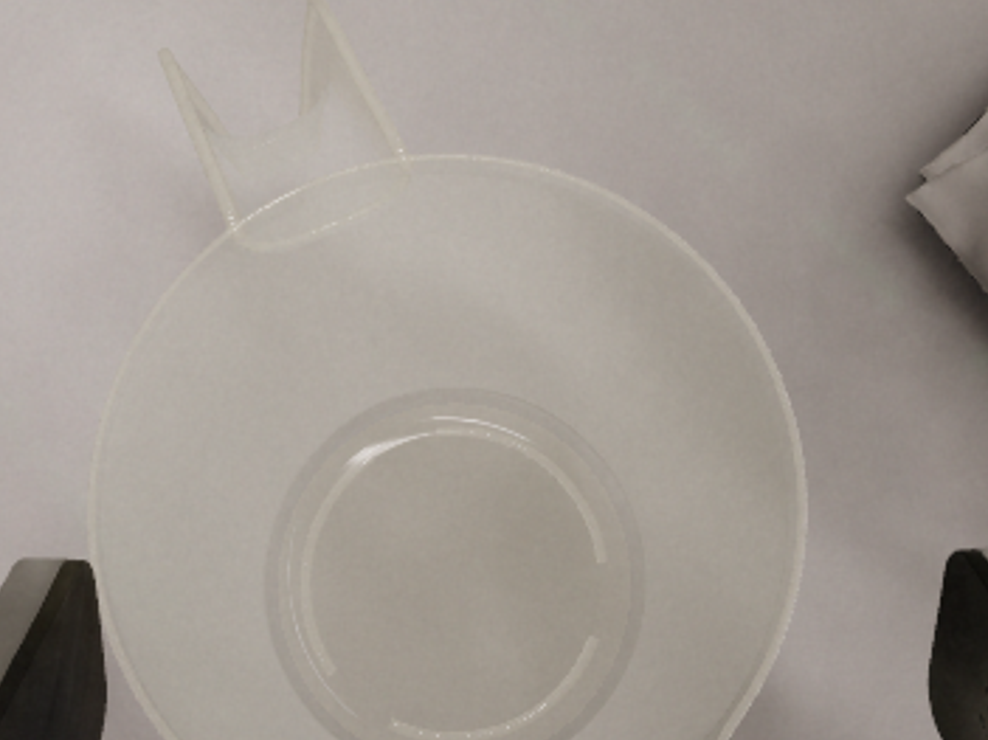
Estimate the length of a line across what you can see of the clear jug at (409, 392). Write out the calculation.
Physical size ≈ 8.2 cm
Endpoints: (110, 392), (787, 392)
Apparent size = 787 − 110 = 677 px
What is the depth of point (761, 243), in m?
0.246
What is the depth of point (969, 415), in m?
0.231
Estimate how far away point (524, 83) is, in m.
0.261
